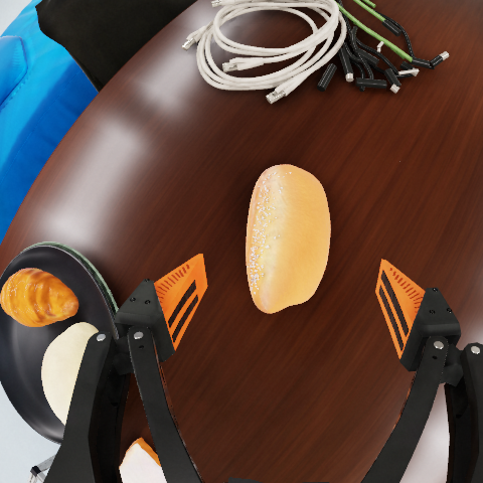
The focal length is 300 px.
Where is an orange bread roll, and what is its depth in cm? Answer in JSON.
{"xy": [289, 259], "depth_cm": 23.7}
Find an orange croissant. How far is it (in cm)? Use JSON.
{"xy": [30, 305], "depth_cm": 24.5}
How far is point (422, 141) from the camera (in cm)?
32.1
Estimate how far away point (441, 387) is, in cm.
27.4
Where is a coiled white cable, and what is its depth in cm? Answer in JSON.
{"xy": [288, 78], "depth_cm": 33.2}
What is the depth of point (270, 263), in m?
0.234
